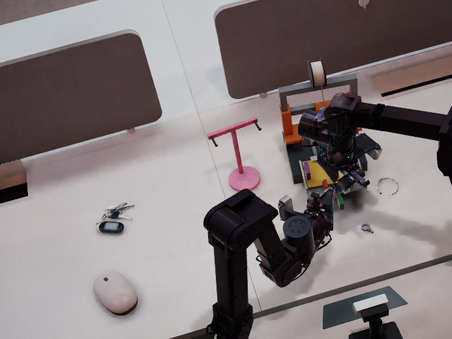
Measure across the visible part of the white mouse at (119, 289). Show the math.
Physical size ≈ 8.1 cm
Opposite edges: (101, 303), (130, 282)
Apparent size = √((130 - 101)² + (303 - 282)²) = 36 px
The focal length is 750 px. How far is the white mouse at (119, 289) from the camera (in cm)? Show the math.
Distance from the camera = focal length · physical size / apparent size = 750 · 8.1 / 36 = 168.8 cm
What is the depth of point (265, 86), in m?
2.16
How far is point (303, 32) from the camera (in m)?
2.06
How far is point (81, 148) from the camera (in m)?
2.14
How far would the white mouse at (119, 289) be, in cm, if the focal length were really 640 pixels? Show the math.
Distance from the camera = focal length · physical size / apparent size = 640 · 8.1 / 36 = 144.0 cm
